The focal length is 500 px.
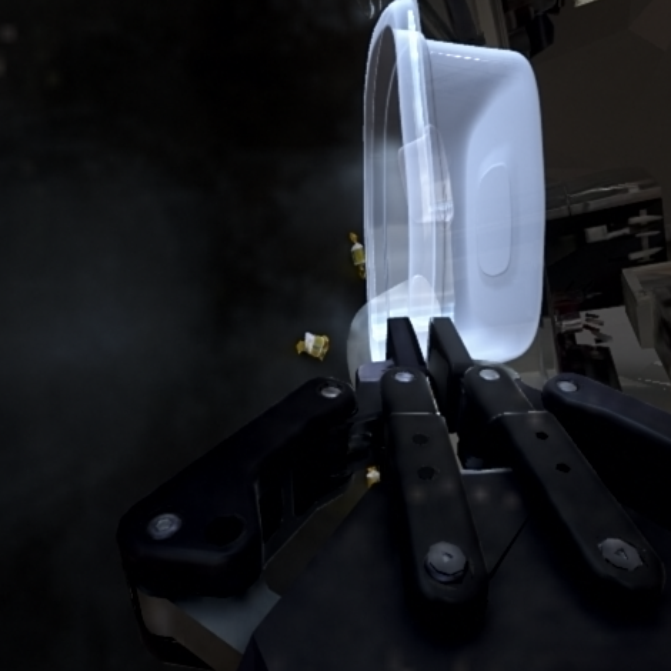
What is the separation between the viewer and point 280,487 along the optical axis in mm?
105

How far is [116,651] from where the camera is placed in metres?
0.24

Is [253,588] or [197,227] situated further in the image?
[197,227]

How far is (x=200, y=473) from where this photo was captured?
9.5 centimetres

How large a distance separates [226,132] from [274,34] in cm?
16.5

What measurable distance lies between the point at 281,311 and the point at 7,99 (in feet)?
0.74

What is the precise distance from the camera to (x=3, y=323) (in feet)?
0.68

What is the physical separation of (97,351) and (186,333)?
0.204 feet

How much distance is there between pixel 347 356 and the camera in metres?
0.49

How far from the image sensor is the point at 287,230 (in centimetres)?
43.0

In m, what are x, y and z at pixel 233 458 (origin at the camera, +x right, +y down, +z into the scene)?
(-0.019, 0.023, 0.098)

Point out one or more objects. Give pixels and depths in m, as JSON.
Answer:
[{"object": "plastic container", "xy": [473, 220], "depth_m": 0.169}]

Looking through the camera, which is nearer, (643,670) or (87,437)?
(643,670)

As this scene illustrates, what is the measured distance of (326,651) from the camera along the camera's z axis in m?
0.07

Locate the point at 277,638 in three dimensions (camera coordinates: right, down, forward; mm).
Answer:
(-8, 40, 70)

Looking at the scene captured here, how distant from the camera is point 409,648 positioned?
0.07m

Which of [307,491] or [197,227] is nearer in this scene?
[307,491]

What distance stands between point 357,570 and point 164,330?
0.23 m
